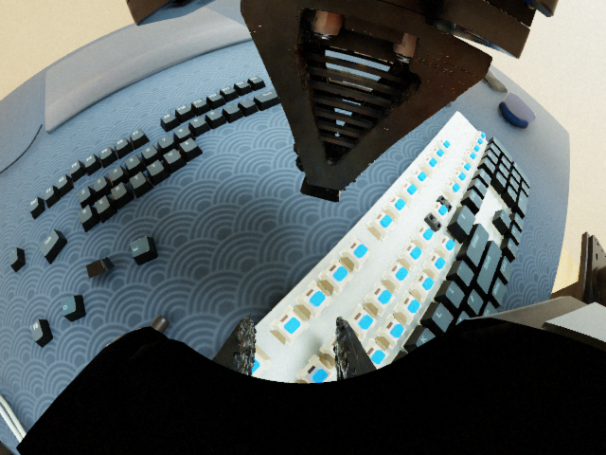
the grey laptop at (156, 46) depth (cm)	30.8
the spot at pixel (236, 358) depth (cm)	8.5
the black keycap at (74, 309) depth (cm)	13.4
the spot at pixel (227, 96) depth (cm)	25.7
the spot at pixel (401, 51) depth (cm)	5.3
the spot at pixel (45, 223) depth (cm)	16.8
